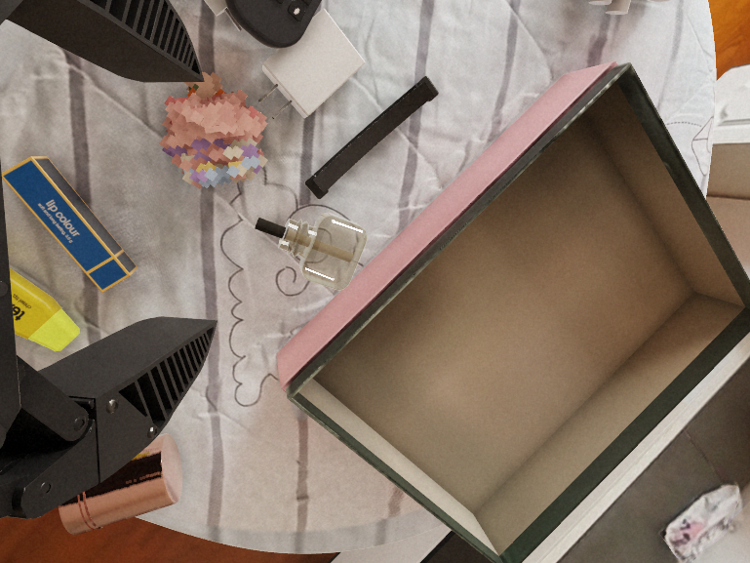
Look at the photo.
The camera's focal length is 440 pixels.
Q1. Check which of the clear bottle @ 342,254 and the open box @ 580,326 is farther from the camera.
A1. The open box

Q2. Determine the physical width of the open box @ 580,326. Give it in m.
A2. About 0.295 m

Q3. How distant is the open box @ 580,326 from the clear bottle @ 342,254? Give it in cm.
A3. About 22.3 cm

